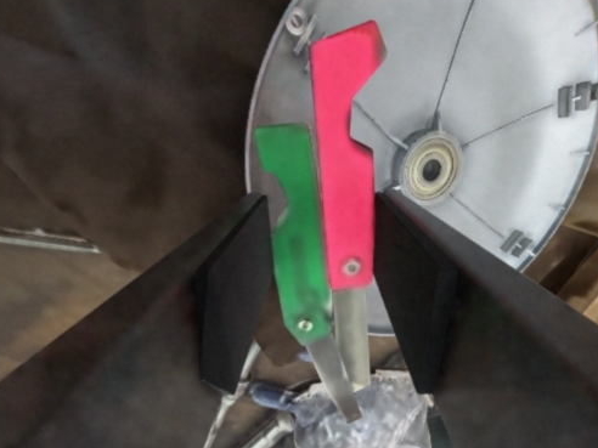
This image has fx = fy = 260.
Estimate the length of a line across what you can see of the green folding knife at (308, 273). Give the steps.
Physical size ≈ 1.9 cm
Edge pixels: (276, 279), (329, 270)
Apparent size = √((329 − 276)² + (279 − 270)²) = 54 px
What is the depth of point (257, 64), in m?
0.12
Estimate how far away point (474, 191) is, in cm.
16.8
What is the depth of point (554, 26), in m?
0.13
